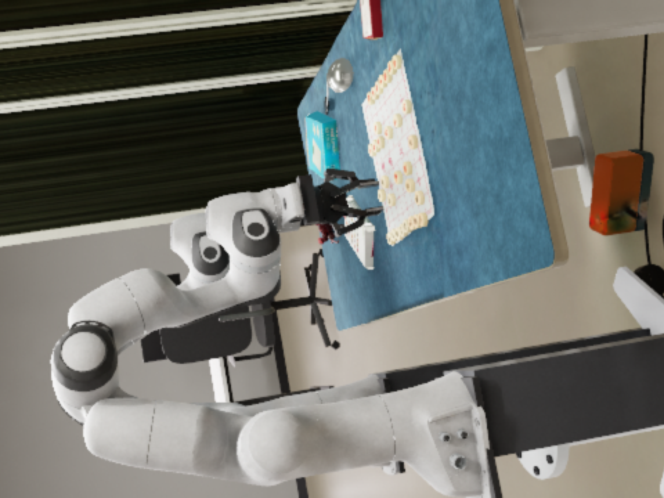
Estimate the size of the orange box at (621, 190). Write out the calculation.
Real size: about 20.2 cm
Edge pixels: (617, 233), (625, 150)
Apparent size = sqrt((625 - 617)^2 + (233 - 150)^2) = 83 px
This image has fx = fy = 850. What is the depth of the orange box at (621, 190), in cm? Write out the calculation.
Depth = focal length * real size / apparent size = 850 * 20.2 / 83 = 206.9 cm
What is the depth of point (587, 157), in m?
2.262
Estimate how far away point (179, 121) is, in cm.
240.5
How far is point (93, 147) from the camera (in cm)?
241.4
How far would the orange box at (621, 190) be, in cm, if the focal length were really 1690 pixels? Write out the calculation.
Depth = focal length * real size / apparent size = 1690 * 20.2 / 83 = 411.3 cm
